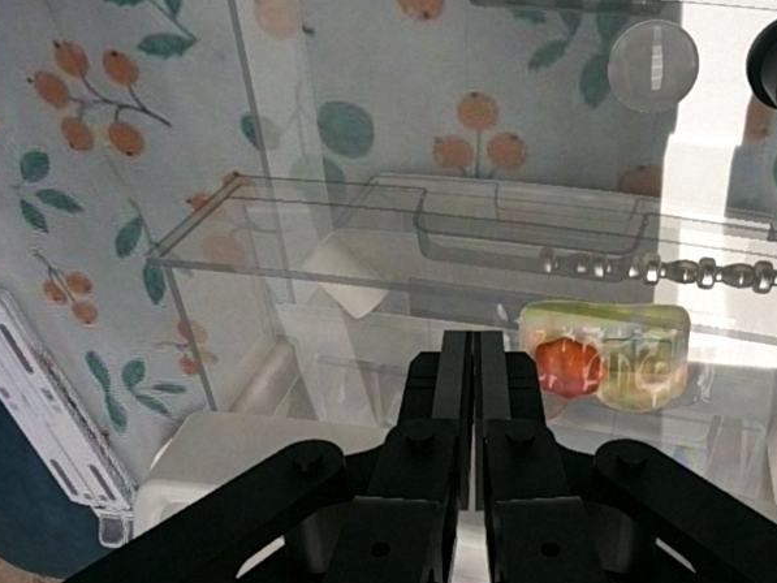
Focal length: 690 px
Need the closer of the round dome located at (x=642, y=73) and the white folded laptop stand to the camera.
round dome
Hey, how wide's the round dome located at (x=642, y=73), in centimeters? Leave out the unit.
3.0
